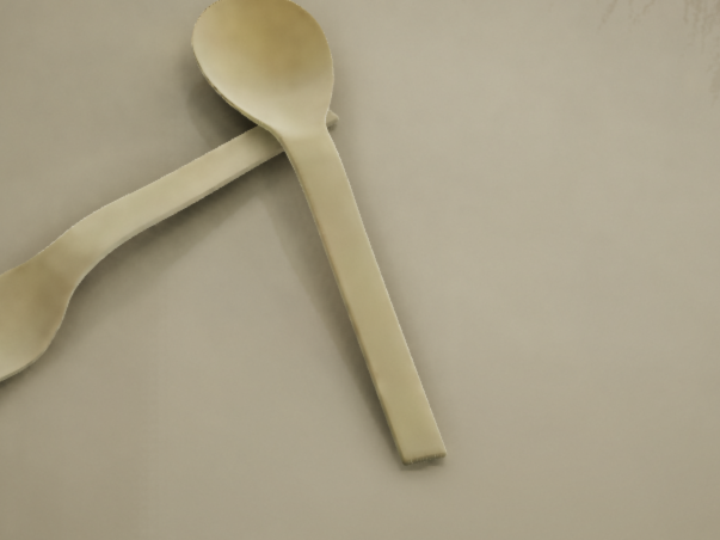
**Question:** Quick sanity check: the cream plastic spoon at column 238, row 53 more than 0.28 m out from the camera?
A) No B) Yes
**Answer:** B) Yes

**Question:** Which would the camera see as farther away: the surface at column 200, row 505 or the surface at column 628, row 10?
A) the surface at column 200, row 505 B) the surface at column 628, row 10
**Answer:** B) the surface at column 628, row 10

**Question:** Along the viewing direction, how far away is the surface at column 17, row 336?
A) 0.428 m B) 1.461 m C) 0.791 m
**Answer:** A) 0.428 m

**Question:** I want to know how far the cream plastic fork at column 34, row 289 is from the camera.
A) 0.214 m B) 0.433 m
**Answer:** B) 0.433 m

